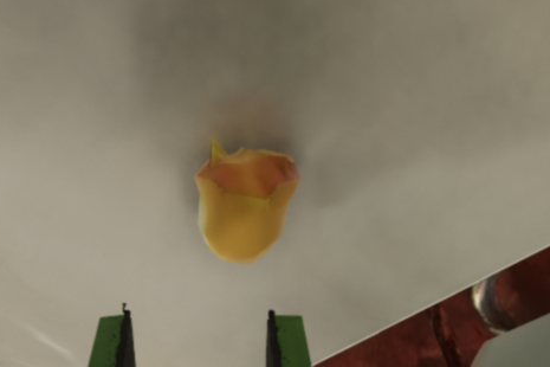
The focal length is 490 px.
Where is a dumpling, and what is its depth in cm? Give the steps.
Location: (244, 180)
Endpoints: (226, 261), (254, 150)
Size in the image = sqrt((254 - 226)**2 + (261 - 150)**2) = 114 px
Real size ~ 3.7 cm
Depth = focal length * real size / size in the image = 490 * 3.7 / 114 = 15.9 cm
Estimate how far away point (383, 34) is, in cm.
14.0
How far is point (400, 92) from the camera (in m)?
0.151
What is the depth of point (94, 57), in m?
0.144
